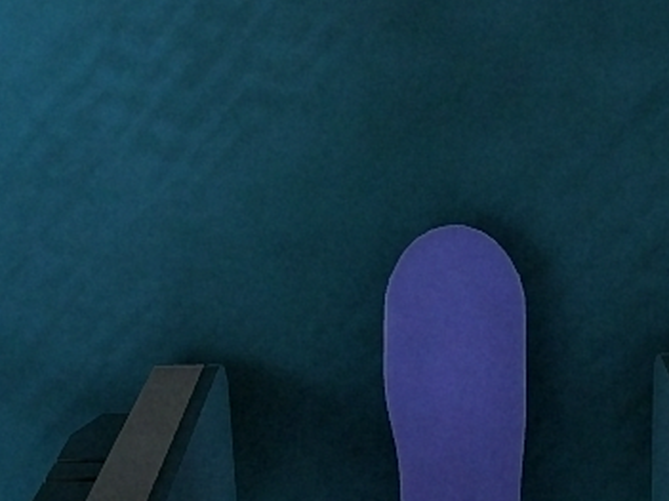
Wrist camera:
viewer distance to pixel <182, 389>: 14.8 centimetres.
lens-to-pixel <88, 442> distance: 14.7 centimetres.
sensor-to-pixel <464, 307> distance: 13.7 centimetres.
